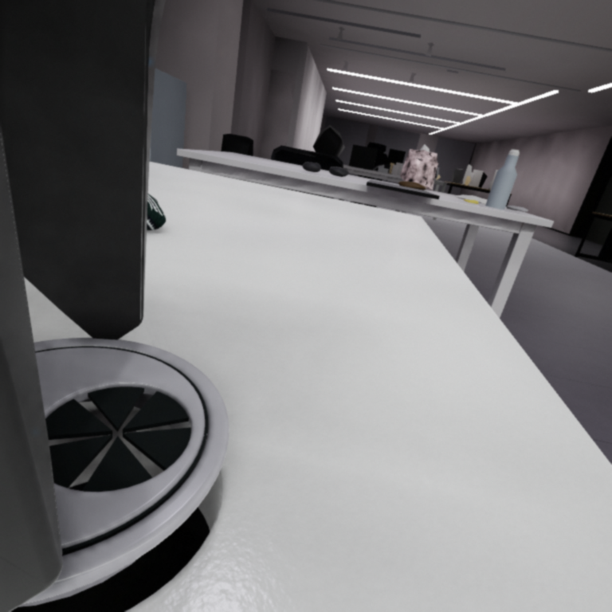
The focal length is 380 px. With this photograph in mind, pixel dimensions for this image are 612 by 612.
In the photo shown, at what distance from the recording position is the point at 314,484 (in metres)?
0.090

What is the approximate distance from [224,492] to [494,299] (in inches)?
64.56

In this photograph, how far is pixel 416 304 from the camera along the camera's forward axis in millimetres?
228

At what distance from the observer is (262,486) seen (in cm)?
8.7

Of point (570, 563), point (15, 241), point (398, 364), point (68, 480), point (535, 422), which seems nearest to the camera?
point (15, 241)

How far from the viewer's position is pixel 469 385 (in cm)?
14.8

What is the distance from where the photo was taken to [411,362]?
15.7cm

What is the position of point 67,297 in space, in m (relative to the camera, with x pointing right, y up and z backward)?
(-0.056, 0.002, -0.090)

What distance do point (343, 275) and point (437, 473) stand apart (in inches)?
6.65

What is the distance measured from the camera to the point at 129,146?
0.080 m

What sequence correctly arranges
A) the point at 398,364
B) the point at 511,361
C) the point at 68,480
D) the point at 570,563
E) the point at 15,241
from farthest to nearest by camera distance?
the point at 511,361 > the point at 398,364 > the point at 570,563 > the point at 68,480 > the point at 15,241

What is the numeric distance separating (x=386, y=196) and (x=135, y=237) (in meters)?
1.453

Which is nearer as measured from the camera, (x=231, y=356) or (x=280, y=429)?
(x=280, y=429)

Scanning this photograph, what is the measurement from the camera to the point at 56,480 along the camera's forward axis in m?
0.062

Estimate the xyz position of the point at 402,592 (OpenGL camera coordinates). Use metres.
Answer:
(0.018, -0.053, -0.071)

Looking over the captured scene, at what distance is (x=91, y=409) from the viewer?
0.100m

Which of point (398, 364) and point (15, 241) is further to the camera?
point (398, 364)

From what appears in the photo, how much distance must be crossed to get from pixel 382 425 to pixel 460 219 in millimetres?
1484

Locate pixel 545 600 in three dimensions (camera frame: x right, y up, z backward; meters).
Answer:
(0.046, -0.057, -0.074)

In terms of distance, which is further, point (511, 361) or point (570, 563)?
point (511, 361)

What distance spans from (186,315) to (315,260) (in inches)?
5.35

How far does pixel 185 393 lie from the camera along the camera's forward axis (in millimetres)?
85

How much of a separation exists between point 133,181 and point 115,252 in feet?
0.055
